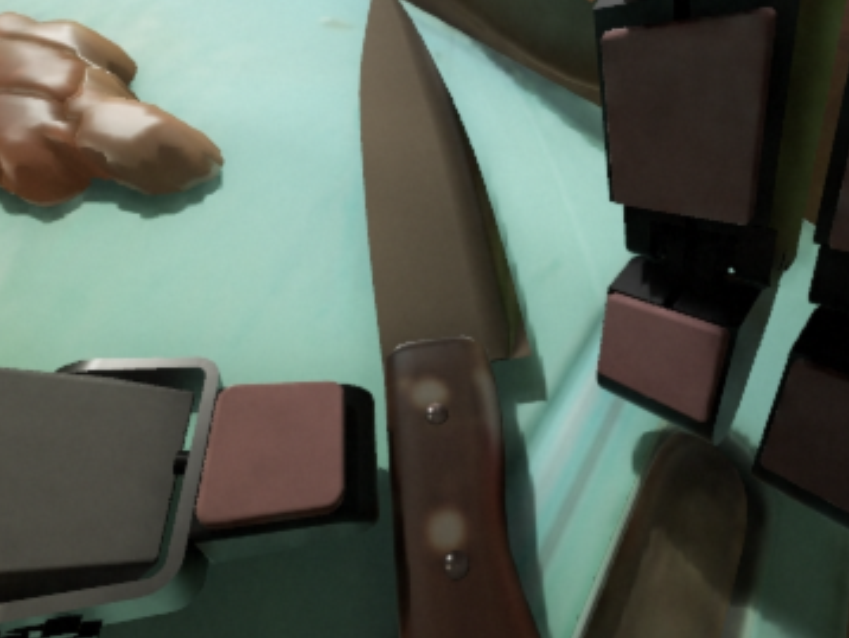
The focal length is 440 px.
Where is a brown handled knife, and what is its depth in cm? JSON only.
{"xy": [437, 420], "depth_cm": 9.1}
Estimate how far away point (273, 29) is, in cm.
17.6
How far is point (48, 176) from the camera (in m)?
0.117
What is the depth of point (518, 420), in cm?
11.0
